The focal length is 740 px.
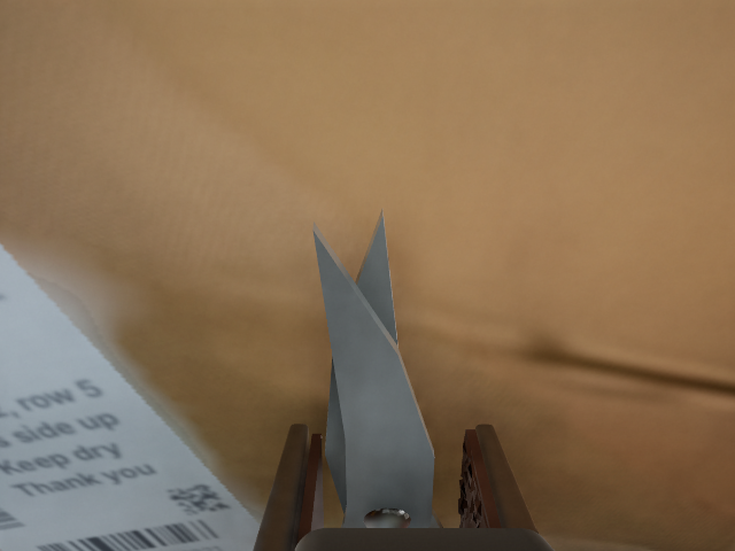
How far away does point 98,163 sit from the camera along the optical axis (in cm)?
12.9

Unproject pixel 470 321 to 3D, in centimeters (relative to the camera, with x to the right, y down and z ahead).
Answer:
(2.1, 1.0, 15.5)

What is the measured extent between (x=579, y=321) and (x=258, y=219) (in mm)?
69

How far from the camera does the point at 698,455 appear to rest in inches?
7.36

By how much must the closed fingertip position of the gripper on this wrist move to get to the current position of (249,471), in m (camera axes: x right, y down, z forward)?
(-0.036, 0.007, 0.032)

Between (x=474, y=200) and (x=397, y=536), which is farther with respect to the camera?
(x=474, y=200)

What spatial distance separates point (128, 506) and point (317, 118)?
0.135 meters

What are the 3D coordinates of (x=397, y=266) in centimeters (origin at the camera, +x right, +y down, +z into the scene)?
(0.6, -0.2, 14.4)

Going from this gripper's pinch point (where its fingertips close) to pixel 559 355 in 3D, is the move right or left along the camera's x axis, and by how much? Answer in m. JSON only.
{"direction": "right", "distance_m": 0.037}

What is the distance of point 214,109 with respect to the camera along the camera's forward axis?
12.1cm

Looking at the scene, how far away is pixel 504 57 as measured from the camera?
0.378 feet

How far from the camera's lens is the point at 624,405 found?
0.570 ft

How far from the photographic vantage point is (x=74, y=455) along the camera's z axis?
0.188 metres

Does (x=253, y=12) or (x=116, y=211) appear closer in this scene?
(x=253, y=12)

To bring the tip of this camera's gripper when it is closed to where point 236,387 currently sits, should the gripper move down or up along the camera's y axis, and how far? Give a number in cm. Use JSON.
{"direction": "up", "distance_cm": 1.8}

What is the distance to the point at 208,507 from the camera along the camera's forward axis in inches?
8.07

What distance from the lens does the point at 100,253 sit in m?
0.142

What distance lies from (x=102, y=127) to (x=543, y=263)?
0.084 metres

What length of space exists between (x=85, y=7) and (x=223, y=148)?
3.0 cm

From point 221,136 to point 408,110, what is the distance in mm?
32

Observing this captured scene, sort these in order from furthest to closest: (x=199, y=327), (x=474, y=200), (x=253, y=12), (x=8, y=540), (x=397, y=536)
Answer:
(x=8, y=540) → (x=199, y=327) → (x=474, y=200) → (x=253, y=12) → (x=397, y=536)

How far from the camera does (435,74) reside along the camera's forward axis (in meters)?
0.117

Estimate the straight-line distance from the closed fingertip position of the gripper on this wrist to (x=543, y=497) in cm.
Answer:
6.1

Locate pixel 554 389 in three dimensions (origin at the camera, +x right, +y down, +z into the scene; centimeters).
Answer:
(4.3, 2.6, 17.0)

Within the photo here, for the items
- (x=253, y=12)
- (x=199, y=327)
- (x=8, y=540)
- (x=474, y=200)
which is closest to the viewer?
(x=253, y=12)

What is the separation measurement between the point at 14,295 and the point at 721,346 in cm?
14.8

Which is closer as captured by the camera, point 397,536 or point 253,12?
point 397,536
